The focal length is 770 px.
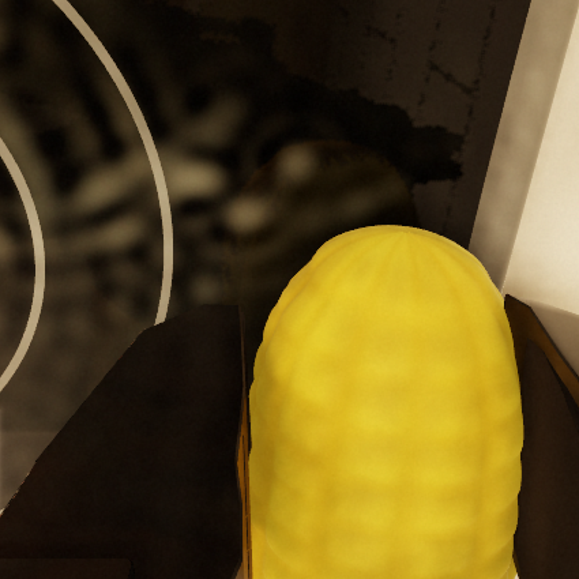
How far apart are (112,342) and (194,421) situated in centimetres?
3.6

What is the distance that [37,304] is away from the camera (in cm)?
9.5

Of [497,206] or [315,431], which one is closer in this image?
[315,431]

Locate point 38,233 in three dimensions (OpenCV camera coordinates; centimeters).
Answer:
(-2.9, -0.7, 9.1)

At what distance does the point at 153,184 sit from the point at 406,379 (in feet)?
0.13

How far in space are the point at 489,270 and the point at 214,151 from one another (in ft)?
0.13

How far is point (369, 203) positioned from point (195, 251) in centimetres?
2.2

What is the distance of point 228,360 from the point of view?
2.93 inches

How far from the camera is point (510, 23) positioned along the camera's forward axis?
0.09 m

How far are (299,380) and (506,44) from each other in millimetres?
48

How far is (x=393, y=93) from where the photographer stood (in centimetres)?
9.0

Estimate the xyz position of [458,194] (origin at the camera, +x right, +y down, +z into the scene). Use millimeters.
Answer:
(22, -12, 98)

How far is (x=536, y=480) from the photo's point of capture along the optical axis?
7.3 centimetres

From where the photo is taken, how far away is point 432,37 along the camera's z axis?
3.45 inches

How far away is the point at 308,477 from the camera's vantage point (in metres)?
0.07

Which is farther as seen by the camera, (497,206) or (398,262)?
(497,206)

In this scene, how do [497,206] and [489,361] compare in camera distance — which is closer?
[489,361]

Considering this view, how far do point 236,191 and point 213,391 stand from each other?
0.100 ft

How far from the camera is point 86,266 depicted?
0.308ft

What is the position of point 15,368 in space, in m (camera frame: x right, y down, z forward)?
(-0.034, 0.010, 0.099)

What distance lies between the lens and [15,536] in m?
0.06
